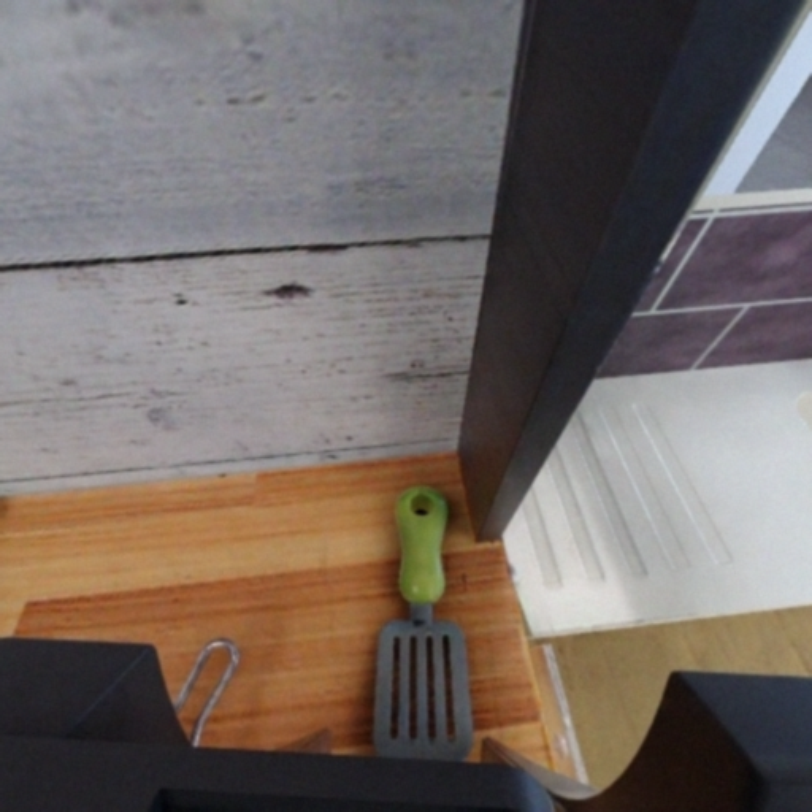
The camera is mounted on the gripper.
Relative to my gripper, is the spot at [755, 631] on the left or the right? right
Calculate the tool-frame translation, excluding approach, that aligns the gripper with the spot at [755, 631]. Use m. 0.224 m to the right and 0.062 m down
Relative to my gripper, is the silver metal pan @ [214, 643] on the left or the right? left
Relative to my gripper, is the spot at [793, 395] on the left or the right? right
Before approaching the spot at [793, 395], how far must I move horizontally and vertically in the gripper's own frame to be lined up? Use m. 0.209 m to the right and 0.096 m up
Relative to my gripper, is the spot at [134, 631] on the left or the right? left
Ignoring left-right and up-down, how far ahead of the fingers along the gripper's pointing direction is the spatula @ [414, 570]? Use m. about 0.036 m
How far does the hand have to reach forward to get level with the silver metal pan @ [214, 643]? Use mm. about 13 mm
